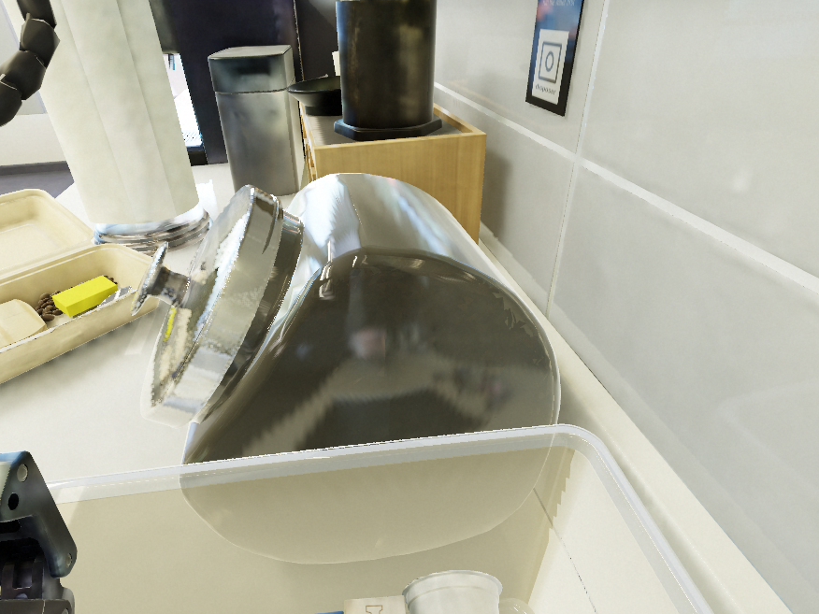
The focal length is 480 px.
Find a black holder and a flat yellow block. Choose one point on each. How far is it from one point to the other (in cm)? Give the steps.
Black holder: at (399, 55), depth ~ 30.5 cm
Flat yellow block: at (81, 297), depth ~ 52.8 cm
Offset across the image ~ 37.0 cm
Depth offset = 52.8 - 30.5 = 22.3 cm
Straight-line distance = sqrt(offset across the image**2 + depth offset**2) = sqrt(37.0**2 + 22.3**2) = 43.2 cm
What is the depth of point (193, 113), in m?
1.554
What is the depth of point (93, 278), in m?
0.583
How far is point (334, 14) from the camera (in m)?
1.055
